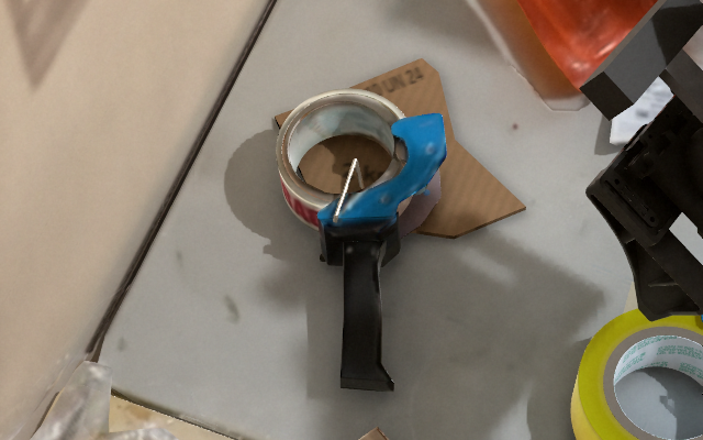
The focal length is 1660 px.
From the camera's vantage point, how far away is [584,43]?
1.245m

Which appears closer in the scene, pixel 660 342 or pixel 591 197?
pixel 591 197

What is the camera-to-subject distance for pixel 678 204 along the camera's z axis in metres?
0.957

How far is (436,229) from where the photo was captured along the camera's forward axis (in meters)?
1.211

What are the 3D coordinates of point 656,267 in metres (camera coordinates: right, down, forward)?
(0.182, 0.029, 0.995)

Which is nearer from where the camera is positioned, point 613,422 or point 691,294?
point 691,294

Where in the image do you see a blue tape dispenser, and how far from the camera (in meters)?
(391, 204), 1.153 meters

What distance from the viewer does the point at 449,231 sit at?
1.210 meters

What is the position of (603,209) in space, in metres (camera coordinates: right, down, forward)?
(0.146, -0.006, 0.965)

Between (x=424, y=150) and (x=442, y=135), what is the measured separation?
17 mm

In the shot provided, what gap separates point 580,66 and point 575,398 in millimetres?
274

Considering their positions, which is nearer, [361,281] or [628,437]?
[628,437]

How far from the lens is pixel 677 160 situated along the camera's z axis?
957 mm

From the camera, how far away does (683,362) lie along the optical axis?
3.727 feet

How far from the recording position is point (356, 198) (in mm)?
1156

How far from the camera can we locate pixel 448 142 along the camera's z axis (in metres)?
1.250

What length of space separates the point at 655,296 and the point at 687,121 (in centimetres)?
11.4

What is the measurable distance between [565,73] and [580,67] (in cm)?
1.2
